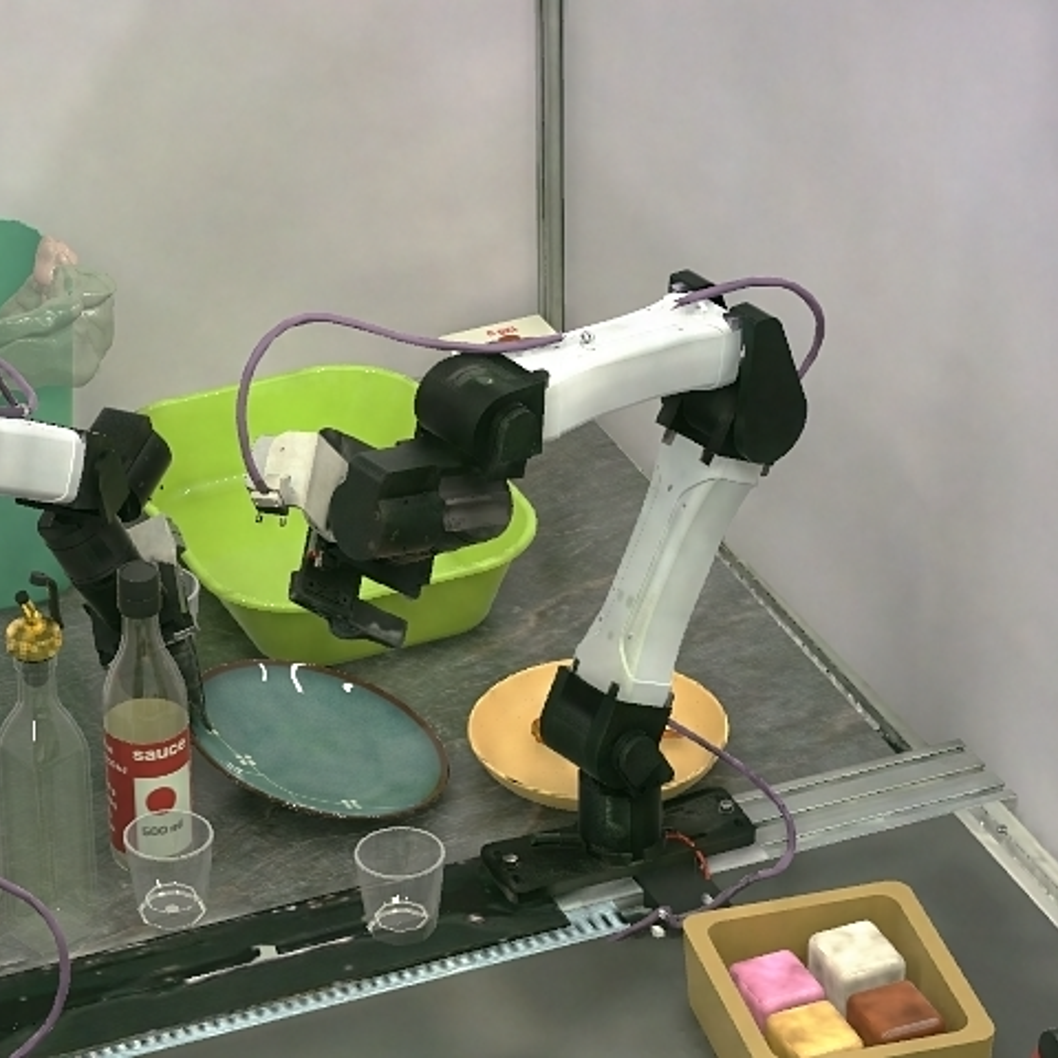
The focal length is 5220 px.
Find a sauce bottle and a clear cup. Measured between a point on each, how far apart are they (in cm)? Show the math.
Sauce bottle: at (159, 737), depth ≈ 382.6 cm
Clear cup: at (179, 840), depth ≈ 385.0 cm
Offset in the image plane ≈ 7.9 cm
Depth offset = 385.0 - 382.6 = 2.4 cm
Straight-line distance = √(offset in the image plane² + depth offset²) = √(7.9² + 2.4²) = 8.3 cm
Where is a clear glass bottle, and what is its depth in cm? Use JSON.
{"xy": [36, 821], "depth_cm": 373.9}
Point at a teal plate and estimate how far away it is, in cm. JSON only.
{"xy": [303, 710], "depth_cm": 403.7}
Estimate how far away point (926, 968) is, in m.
3.673
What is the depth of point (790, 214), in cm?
409.4
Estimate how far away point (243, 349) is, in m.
4.499
